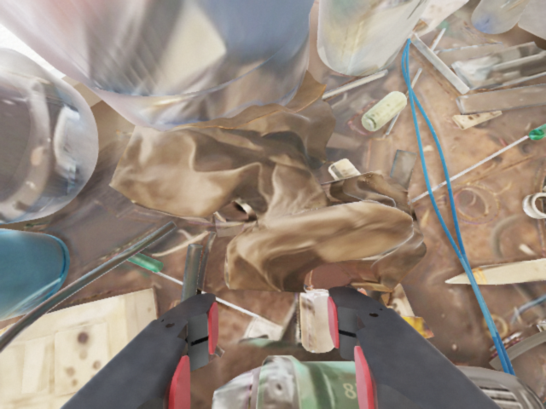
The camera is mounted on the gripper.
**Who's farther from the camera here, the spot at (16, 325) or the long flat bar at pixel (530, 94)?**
The long flat bar at pixel (530, 94), I'd say.

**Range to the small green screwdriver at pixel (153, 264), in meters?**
I'd estimate 0.241 meters.

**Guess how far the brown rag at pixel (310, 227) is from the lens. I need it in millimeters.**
I'd estimate 171 millimeters.

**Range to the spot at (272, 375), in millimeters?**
I'd estimate 171 millimeters.

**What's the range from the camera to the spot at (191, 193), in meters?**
Estimated at 0.225 meters.

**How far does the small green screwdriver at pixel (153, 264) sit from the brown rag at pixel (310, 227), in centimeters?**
Around 19.0 centimeters.

